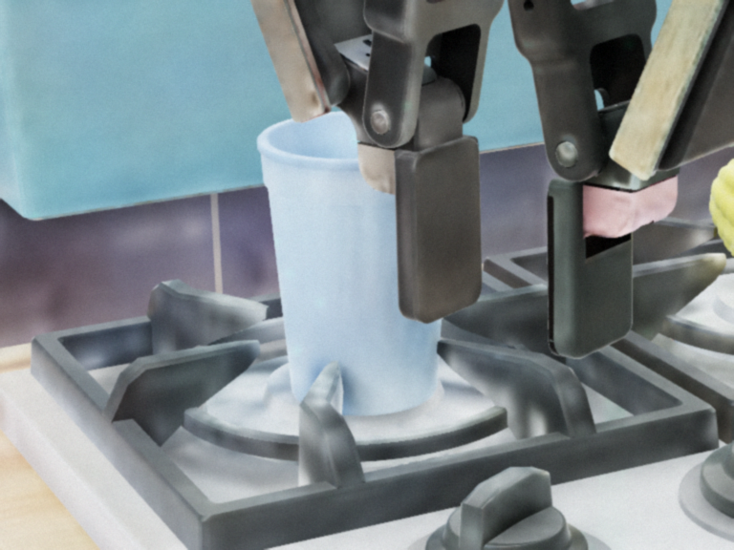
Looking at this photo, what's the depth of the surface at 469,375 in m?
0.56 metres.
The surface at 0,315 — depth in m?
0.67 metres.
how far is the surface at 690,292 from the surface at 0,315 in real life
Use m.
0.21 metres.
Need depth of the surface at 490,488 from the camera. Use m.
0.48 metres.
